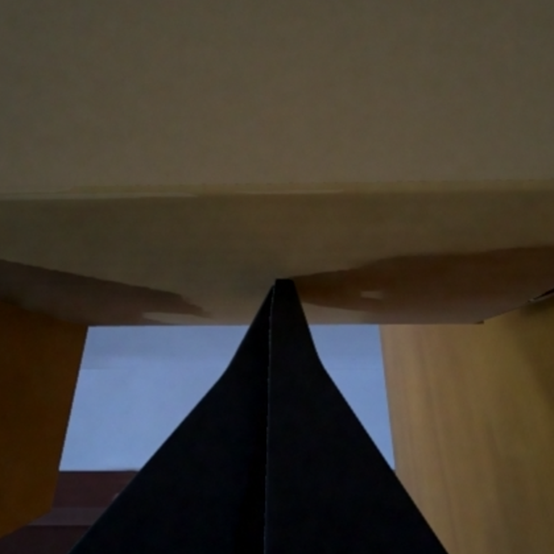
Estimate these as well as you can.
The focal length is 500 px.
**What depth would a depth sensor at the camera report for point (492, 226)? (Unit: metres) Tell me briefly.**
0.077 m, roughly.

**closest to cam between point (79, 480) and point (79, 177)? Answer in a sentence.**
Point (79, 177) is the nearer one.

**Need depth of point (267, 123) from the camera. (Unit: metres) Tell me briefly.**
About 0.071 m.

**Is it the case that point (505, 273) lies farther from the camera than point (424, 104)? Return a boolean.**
true

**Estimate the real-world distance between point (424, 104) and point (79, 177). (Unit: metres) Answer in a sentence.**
I get 0.050 m.

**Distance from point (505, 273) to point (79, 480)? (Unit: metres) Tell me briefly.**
About 1.439 m apart.

